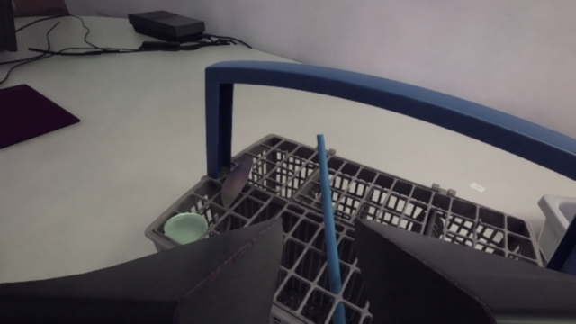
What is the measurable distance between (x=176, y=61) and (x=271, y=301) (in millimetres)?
837

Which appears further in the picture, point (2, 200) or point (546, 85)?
point (546, 85)

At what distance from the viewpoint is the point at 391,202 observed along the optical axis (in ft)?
1.310

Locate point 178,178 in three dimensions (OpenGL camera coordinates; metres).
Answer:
(-0.151, -0.023, -0.422)

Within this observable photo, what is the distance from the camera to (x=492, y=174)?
460 millimetres

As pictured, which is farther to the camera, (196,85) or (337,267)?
(196,85)

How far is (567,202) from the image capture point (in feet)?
1.072

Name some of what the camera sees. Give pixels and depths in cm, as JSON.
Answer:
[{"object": "desk mat", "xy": [27, 112], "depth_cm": 55.1}, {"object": "blue utensil", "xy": [324, 176], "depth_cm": 16.0}, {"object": "black box", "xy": [157, 29], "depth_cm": 95.2}]

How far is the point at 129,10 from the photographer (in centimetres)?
135.1

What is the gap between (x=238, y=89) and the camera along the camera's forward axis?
0.680 metres

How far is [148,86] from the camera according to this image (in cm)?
67.1

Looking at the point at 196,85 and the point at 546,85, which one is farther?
the point at 196,85

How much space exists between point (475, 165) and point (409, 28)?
0.342 metres

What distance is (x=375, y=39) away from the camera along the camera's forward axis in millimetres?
712

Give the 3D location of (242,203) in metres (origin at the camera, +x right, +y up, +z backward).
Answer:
(-0.037, -0.034, -0.248)

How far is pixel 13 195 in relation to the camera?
38.2 cm

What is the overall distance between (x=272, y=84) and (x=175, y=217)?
0.090 meters

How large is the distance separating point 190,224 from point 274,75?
0.104 metres
